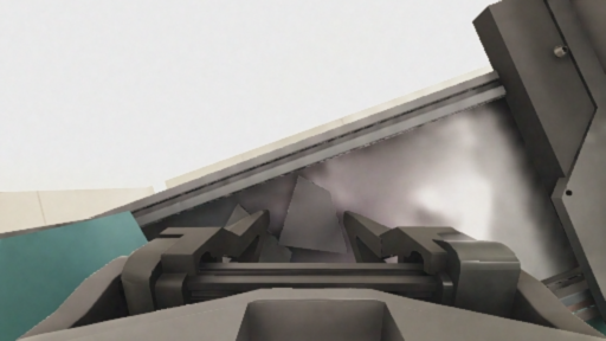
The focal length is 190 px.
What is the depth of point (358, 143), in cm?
14.3
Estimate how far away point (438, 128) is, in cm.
16.2
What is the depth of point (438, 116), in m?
0.14
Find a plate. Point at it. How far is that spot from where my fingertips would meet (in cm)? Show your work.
Where the fingertips would meet: pixel (306, 222), depth ~ 15.3 cm
Plate: pixel (310, 231), depth ~ 15.5 cm
Forward = object depth - fingertip depth = 15.5 - 15.3 = 0.2 cm
Right of the fingertips ~ 0.3 cm
Down from the fingertips ~ 0.8 cm
Total distance = sqrt(forward**2 + right**2 + down**2) = sqrt(0.2**2 + 0.3**2 + 0.8**2) = 0.9 cm
